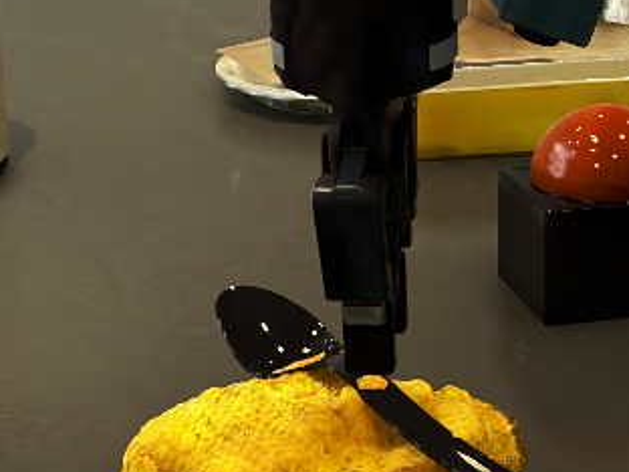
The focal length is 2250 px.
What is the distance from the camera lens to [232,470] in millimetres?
1095

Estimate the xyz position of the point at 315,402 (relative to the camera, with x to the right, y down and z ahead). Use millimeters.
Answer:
(1, 84, 1143)

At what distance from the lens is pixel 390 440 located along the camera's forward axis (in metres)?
1.120

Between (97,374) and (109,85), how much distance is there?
615mm

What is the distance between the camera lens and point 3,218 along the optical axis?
1.563 m

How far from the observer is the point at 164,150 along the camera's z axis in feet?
5.589

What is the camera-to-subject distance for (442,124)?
165.1 cm

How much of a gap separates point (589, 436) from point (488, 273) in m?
0.253

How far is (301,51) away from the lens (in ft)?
2.987

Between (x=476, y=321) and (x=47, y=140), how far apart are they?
49.9cm

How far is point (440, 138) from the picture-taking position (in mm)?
1655

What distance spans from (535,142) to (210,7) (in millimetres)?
545

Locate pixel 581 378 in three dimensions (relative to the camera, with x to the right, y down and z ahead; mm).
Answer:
(151, 80, 1277)

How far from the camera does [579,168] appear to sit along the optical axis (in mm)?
1338
